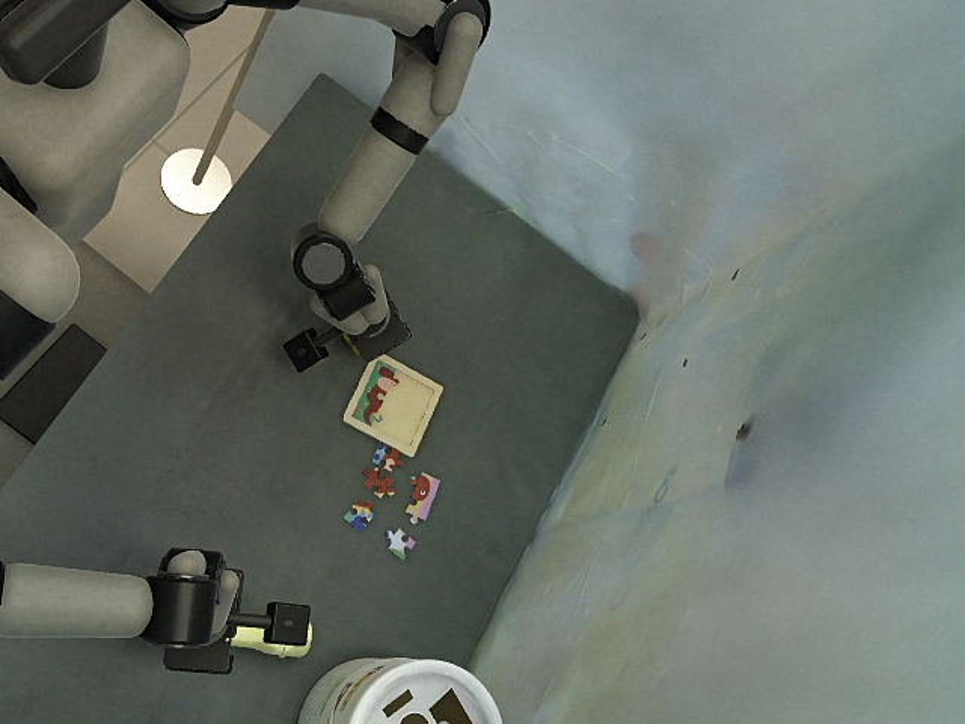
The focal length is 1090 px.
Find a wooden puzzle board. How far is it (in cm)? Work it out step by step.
Pixel: (395, 427)
Edge pixels: (357, 384), (428, 422)
Apparent span = √((428 - 357)² + (422 - 384)²) = 81 px
Real span ≈ 11.0 cm
Distance = focal length · real span / apparent span = 1090 · 11.0 / 81 = 148.0 cm
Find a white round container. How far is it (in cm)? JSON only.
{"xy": [338, 688], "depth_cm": 124.6}
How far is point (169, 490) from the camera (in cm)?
132.6
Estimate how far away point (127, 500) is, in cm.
130.4
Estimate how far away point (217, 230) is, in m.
1.432
